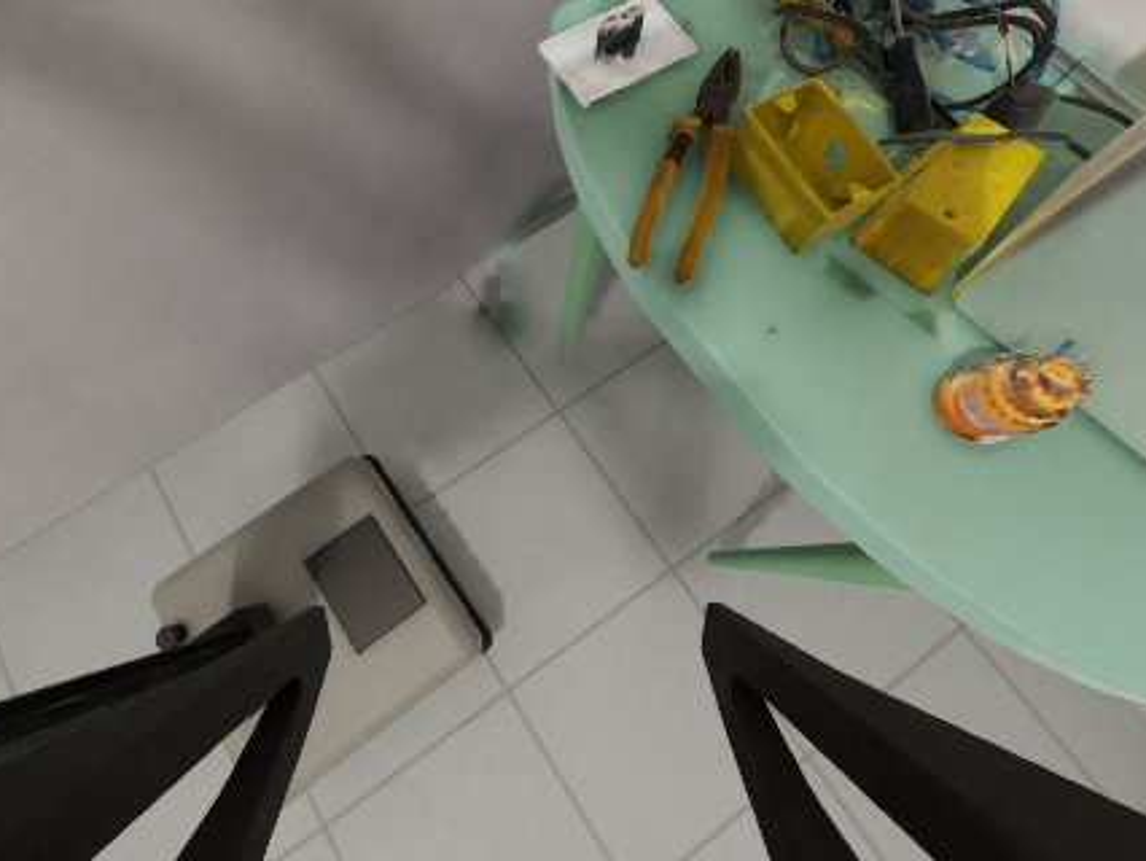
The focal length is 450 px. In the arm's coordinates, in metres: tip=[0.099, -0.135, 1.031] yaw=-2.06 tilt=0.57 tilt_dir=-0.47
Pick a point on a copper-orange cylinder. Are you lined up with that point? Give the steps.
Copper-orange cylinder: at (1018, 399)
Spot straight below the gripper: (526, 547)
Gap right in the image: about 0.306 m
Gap up in the image: about 0.100 m
Image right, in the arm's axes = (cos(yaw), sin(yaw)) = (cos(-2.06), sin(-2.06)) = (-0.470, -0.883)
Image up, in the arm's axes = (-sin(yaw), cos(yaw)) = (0.883, -0.470)
Move = gap right * image right + gap up * image up = 0.306 * (-0.470, -0.883) + 0.100 * (0.883, -0.470) = (-0.056, -0.317) m
Target = tip + move = (0.099, -0.135) + (-0.056, -0.317) = (0.043, -0.452) m
Distance to move = sqrt((-0.056)^2 + (-0.317)^2) = 0.322 m
Lined up (within 0.02 m)? 0.322 >= 0.02, so no
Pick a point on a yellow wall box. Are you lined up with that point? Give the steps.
Yellow wall box: at (975, 203)
Spot straight below the gripper: (526, 547)
Gap right in the image: about 0.311 m
Gap up in the image: about 0.241 m
Image right, in the arm's axes = (cos(yaw), sin(yaw)) = (cos(-2.06), sin(-2.06)) = (-0.470, -0.883)
Image up, in the arm's axes = (-sin(yaw), cos(yaw)) = (0.883, -0.470)
Move = gap right * image right + gap up * image up = 0.311 * (-0.470, -0.883) + 0.241 * (0.883, -0.470) = (0.067, -0.388) m
Target = tip + move = (0.099, -0.135) + (0.067, -0.388) = (0.166, -0.523) m
Distance to move = sqrt(0.067^2 + (-0.388)^2) = 0.394 m
Lined up (within 0.02 m)? 0.394 >= 0.02, so no
